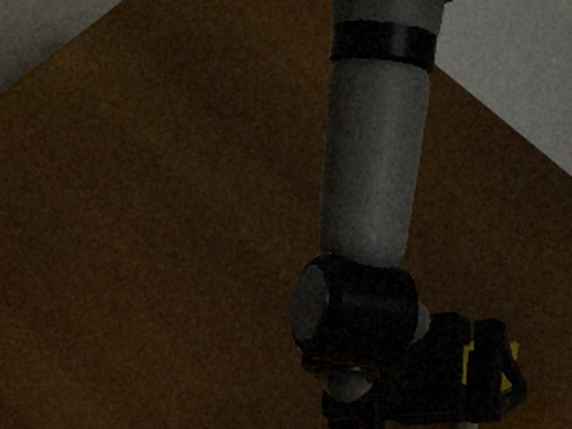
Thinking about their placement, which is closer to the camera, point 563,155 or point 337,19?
point 337,19

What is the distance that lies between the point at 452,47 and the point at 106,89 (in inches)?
17.04

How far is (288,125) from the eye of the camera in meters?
2.41

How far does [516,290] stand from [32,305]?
0.37m

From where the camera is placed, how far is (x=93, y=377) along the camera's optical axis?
233.1 centimetres

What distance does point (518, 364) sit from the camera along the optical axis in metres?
2.23

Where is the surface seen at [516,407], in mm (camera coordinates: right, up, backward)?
(156, -131, -2208)

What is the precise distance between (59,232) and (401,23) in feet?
1.77

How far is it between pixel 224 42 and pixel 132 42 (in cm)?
7.7

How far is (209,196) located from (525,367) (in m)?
0.30

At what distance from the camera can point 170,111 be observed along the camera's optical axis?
96.59 inches

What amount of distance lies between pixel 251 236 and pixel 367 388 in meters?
0.35

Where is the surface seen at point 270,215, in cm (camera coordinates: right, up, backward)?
(-1.2, -0.1, -236.7)

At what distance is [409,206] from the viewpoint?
1955mm

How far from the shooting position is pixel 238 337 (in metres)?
2.31

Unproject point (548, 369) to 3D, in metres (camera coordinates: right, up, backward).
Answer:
(0.179, -0.106, -2.217)

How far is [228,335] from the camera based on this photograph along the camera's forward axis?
7.598 ft

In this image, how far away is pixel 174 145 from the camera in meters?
2.43

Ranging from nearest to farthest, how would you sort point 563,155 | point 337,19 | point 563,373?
point 337,19
point 563,373
point 563,155

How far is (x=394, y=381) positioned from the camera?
206.8cm

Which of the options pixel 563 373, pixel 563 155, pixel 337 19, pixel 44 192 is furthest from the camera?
pixel 563 155

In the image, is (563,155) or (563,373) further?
(563,155)

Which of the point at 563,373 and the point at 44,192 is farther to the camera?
the point at 44,192
